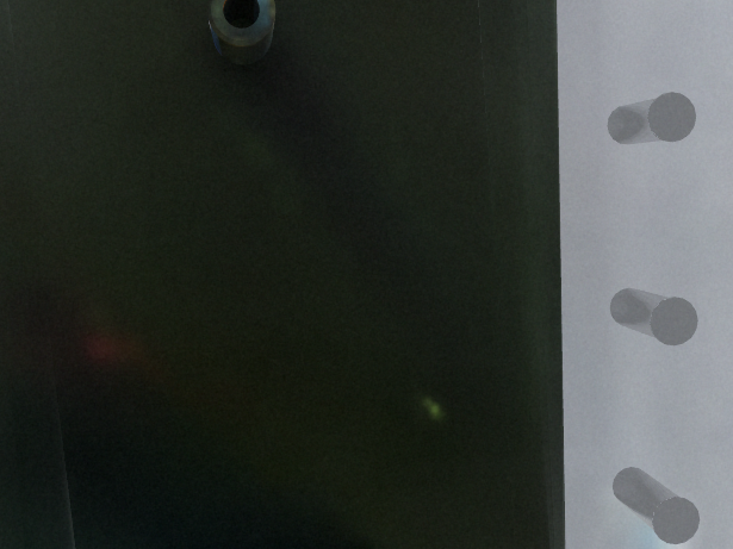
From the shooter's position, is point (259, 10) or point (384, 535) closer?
point (259, 10)

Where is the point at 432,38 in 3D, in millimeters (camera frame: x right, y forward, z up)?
(8, 119, 27)

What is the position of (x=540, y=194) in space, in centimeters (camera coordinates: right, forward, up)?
(2.0, 12.2, 0.9)

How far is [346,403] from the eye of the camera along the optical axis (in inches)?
4.77

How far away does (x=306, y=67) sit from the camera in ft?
0.39

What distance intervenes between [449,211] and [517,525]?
3.9cm

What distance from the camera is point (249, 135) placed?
0.12m

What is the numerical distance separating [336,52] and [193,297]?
33 millimetres

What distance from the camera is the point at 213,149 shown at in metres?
0.12

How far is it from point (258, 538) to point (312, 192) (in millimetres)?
42

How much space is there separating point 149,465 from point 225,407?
0.037ft

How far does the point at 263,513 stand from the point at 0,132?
0.05 meters

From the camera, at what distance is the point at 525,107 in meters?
0.12

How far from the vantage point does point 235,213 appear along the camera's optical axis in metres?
0.12

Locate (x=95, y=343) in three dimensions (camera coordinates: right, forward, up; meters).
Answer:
(-0.031, 0.117, -0.008)

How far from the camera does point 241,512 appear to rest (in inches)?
4.76

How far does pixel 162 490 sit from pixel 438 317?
3.8 centimetres

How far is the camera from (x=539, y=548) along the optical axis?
0.411 feet

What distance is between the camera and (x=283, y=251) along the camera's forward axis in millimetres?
119
